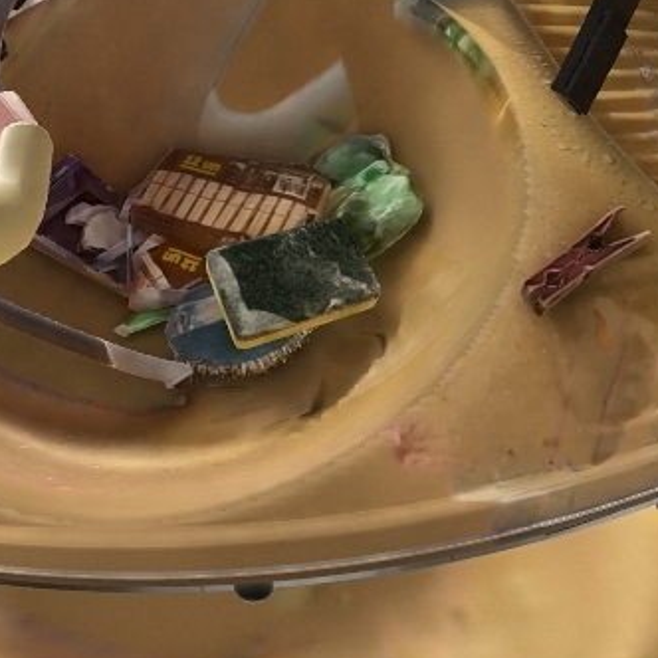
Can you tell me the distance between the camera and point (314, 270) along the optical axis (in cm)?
36.2

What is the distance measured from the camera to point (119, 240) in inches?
17.37

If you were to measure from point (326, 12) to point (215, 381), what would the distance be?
0.30 metres

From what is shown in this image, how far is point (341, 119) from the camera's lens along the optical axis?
0.44 m

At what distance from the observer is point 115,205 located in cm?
44.8

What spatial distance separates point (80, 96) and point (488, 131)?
34.9 centimetres

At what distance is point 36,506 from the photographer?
0.687ft

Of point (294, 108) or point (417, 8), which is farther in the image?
point (294, 108)

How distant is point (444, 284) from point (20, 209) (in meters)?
0.25

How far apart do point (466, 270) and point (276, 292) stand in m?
0.12

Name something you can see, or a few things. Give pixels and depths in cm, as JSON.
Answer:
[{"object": "dark red clothespin", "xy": [581, 272], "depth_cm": 22.7}, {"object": "green plastic bag", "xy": [387, 189], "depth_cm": 39.6}, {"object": "open purple box", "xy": [68, 185], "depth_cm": 42.0}]

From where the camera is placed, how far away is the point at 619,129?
1.382 feet

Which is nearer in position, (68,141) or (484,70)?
(484,70)

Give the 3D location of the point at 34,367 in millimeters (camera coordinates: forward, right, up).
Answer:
(375, -215, -34)

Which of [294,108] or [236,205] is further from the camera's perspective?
[294,108]

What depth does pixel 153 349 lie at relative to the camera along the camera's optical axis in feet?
1.36

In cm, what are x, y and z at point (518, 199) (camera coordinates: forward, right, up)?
(27.1, 9.8, 6.4)

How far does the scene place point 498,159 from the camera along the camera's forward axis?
12.04 inches
